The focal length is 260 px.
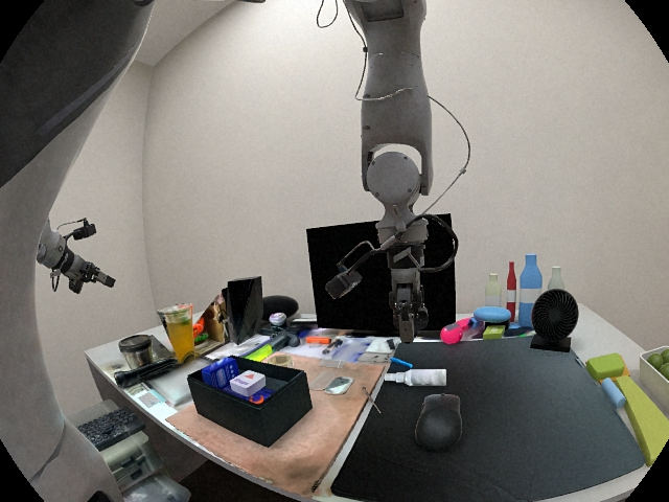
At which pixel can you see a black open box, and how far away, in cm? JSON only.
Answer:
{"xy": [216, 402], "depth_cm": 32.9}

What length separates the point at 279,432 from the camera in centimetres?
31.7

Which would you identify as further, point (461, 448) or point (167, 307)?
point (167, 307)

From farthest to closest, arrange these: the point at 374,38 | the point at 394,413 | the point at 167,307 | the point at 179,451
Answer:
the point at 179,451 → the point at 167,307 → the point at 394,413 → the point at 374,38

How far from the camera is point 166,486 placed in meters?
0.379

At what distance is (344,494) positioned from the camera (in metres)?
0.207

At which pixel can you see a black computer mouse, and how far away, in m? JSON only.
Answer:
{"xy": [444, 414], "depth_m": 0.283}

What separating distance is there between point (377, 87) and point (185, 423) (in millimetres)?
607

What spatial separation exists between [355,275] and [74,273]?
59.7cm

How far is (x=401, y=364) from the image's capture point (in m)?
0.504

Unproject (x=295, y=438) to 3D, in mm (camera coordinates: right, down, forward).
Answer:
(-57, 273, 314)

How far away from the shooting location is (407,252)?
36.2cm

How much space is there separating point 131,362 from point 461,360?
29.98 inches

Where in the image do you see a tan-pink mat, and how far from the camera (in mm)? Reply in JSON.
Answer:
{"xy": [299, 451], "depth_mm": 287}

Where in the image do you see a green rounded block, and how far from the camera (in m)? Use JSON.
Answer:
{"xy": [602, 366], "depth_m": 0.257}

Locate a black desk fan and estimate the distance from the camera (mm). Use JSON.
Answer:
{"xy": [549, 329], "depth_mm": 413}

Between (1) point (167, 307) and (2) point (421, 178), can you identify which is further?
(1) point (167, 307)

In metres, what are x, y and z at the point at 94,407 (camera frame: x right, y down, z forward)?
(-0.787, 0.513, 0.498)

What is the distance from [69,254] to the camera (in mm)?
356

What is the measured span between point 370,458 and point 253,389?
219 millimetres

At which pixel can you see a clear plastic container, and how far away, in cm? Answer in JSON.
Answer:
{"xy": [346, 383], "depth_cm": 46.0}

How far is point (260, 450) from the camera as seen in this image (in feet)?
0.943

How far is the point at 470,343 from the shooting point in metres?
0.540
